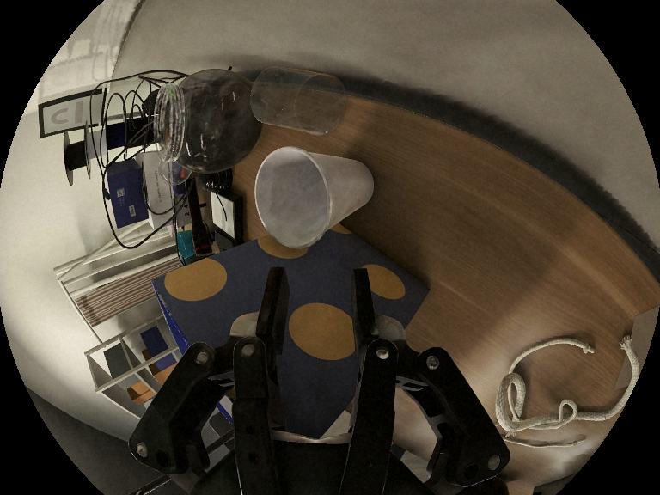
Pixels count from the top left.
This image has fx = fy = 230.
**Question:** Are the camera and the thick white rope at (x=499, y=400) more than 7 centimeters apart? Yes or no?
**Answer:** Yes

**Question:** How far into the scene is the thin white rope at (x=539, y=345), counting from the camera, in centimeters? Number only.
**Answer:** 17.3

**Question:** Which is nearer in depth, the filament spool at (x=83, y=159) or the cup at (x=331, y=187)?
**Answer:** cup

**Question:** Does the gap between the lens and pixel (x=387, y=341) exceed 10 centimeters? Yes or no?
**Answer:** No

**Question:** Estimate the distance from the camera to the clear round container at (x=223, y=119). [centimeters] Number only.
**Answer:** 24.5

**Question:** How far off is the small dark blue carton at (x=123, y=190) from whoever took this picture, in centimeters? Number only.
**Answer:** 41.6

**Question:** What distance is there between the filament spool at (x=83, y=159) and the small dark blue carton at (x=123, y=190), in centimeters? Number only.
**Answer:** 30.8

